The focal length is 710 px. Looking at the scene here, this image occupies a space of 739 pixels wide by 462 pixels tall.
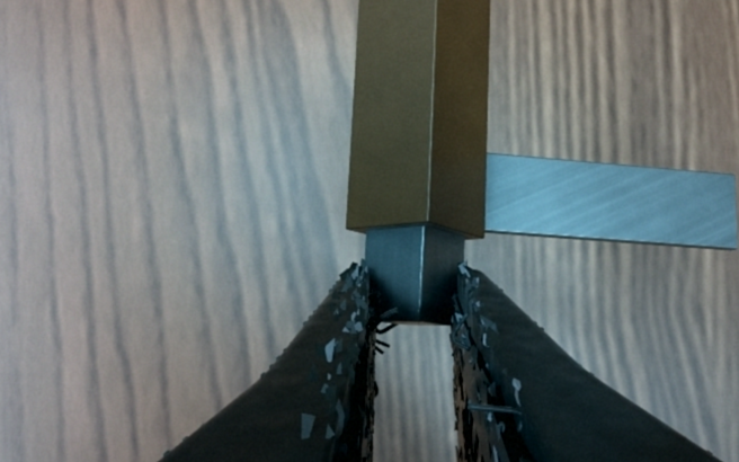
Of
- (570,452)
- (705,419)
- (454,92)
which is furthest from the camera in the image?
(705,419)

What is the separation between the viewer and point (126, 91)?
0.19 meters

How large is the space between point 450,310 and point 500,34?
12.3 cm

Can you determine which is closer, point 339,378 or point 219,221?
point 339,378

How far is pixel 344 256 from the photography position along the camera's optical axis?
18.6cm

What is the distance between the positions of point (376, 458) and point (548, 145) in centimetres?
9.3

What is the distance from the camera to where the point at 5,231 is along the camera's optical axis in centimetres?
18.6

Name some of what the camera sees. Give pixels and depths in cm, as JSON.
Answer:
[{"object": "brown rectangular block", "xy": [428, 195], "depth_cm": 8.9}]

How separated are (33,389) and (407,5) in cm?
14.1

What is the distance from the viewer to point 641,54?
195 mm

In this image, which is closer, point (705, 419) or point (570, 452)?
point (570, 452)

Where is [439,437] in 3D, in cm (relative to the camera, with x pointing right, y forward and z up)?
(1.8, 18.0, -5.2)

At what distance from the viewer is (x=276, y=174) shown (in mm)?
189

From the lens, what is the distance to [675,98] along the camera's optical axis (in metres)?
0.19

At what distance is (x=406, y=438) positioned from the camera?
18.0 cm

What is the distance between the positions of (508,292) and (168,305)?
88 millimetres

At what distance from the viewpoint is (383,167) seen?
0.310ft

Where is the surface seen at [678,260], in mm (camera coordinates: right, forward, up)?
(82, 187, -8)
